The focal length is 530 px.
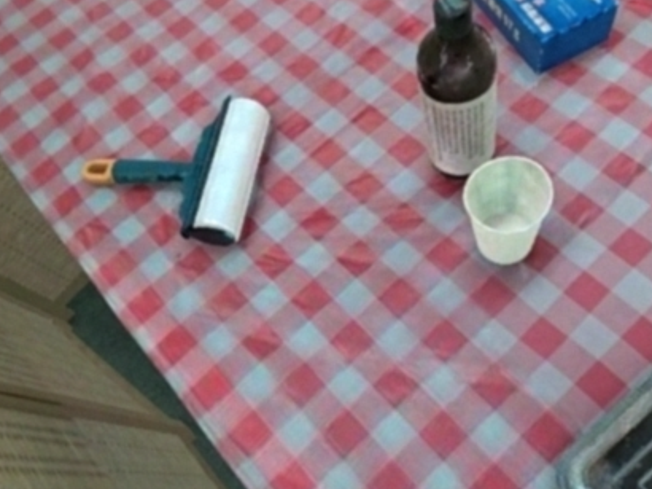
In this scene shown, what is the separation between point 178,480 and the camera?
102.6cm

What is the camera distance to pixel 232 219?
55.7 cm

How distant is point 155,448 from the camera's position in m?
1.06

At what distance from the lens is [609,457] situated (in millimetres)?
389

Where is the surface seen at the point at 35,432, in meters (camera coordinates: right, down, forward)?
(-0.406, 0.276, 0.813)

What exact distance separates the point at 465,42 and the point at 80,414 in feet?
2.86

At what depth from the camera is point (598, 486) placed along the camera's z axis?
1.253 feet

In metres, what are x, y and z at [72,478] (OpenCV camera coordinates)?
(-0.347, 0.334, 0.782)

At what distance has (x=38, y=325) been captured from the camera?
1.33m

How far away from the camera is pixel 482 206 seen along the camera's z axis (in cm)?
49.0

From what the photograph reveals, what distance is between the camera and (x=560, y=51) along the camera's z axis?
55.6cm
